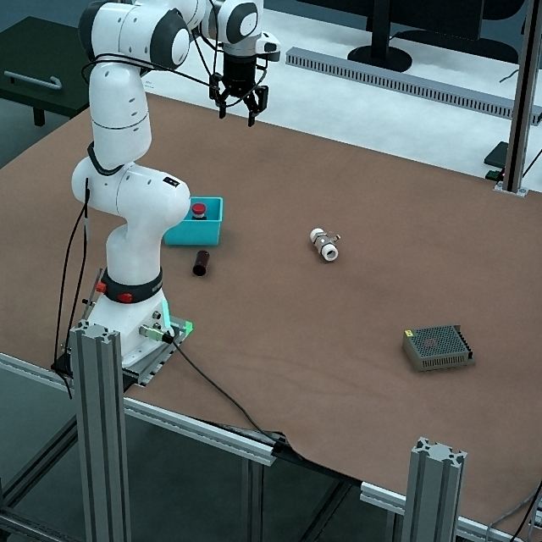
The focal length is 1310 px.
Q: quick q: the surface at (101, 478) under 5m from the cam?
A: yes
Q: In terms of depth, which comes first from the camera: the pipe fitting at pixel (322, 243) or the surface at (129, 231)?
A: surface at (129, 231)
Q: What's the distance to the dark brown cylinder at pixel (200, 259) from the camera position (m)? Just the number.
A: 3.03
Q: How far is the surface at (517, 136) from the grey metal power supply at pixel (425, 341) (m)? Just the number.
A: 0.75
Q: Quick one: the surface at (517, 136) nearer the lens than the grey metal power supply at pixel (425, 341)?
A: no
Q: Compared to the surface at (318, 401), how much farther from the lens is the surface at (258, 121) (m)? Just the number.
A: 1.00
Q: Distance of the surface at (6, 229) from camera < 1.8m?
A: no
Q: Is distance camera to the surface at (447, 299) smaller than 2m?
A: no
